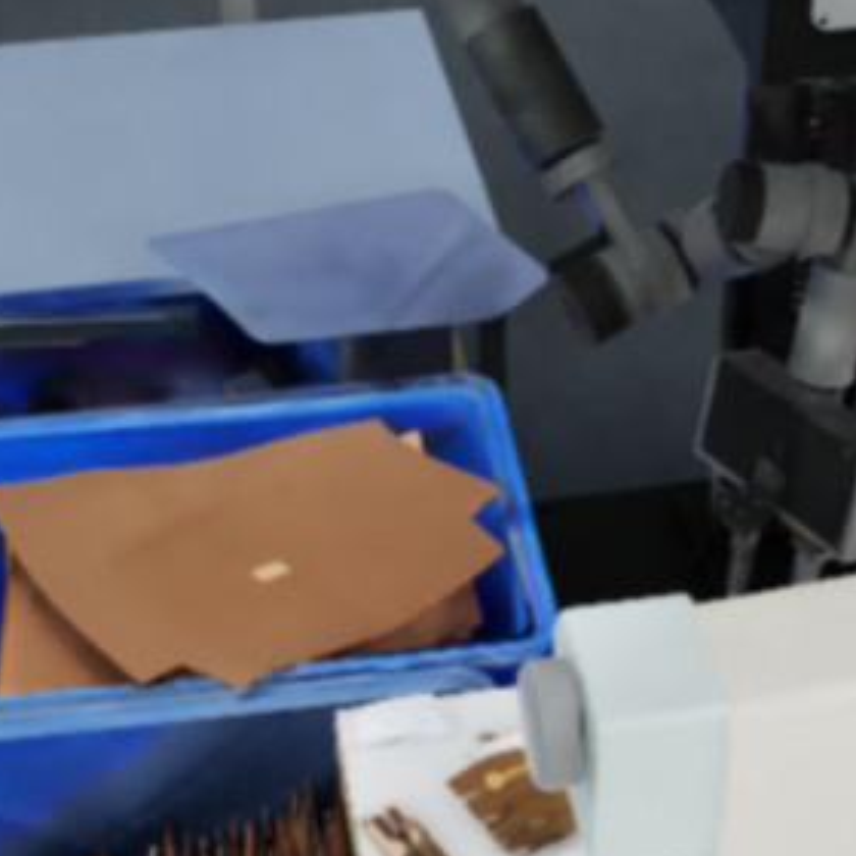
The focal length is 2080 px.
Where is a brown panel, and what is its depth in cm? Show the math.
Location: (273, 524)
Edge pixels: (45, 598), (476, 524)
Apparent size = sqrt((476 - 45)^2 + (598 - 524)^2) = 437 px
Real size: about 35.6 cm
Distance from the camera = focal length * real size / apparent size = 2080 * 35.6 / 437 = 169.4 cm
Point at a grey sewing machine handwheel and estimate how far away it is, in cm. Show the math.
Location: (548, 683)
Edge pixels: (543, 657), (561, 788)
Apparent size = sqrt((561 - 543)^2 + (788 - 657)^2) = 132 px
Real size: about 7.6 cm
Distance from the camera = focal length * real size / apparent size = 2080 * 7.6 / 132 = 119.8 cm
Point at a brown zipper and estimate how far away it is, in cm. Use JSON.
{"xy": [539, 820], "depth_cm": 137.3}
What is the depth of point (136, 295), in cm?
240.1
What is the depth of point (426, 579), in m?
1.702
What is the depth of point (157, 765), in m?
1.585
